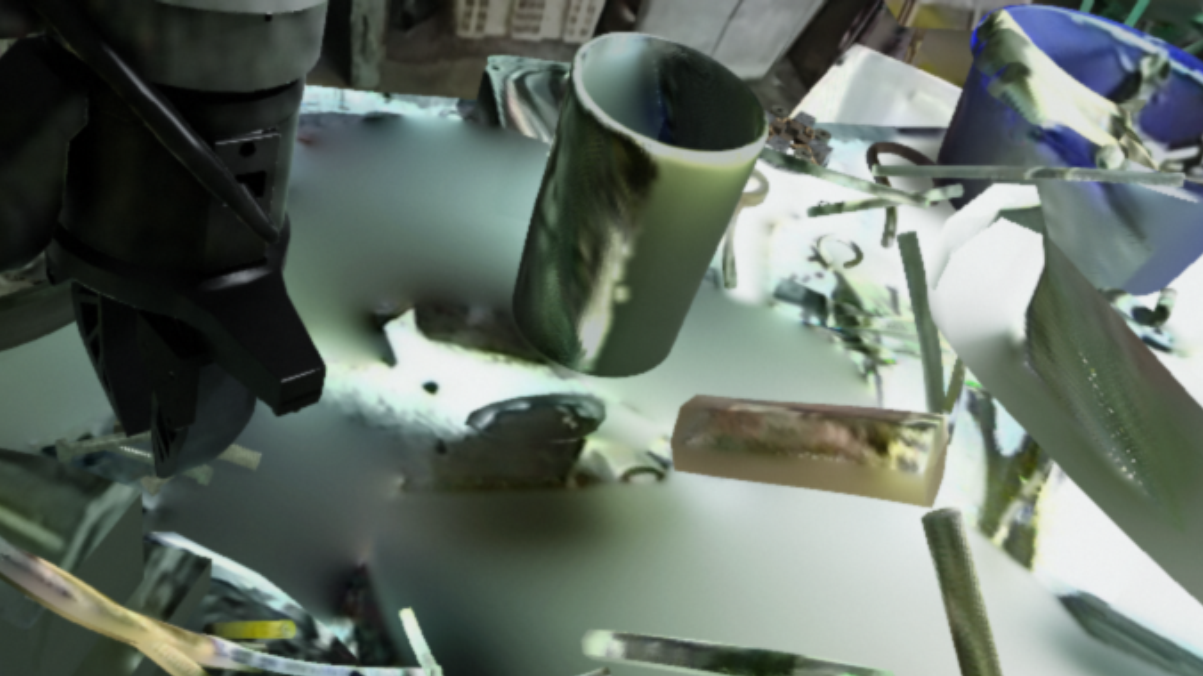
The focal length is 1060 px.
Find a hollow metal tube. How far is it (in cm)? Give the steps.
Position in the image: (598, 251)
Edges: (596, 377), (684, 44)
Apparent size = sqrt((684 - 596)^2 + (377 - 44)^2) = 344 px
True size: about 15.8 cm
Distance = focal length * true size / apparent size = 1060 * 15.8 / 344 = 48.7 cm
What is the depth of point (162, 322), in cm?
31.9
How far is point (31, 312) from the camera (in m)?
0.417
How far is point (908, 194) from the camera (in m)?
0.507
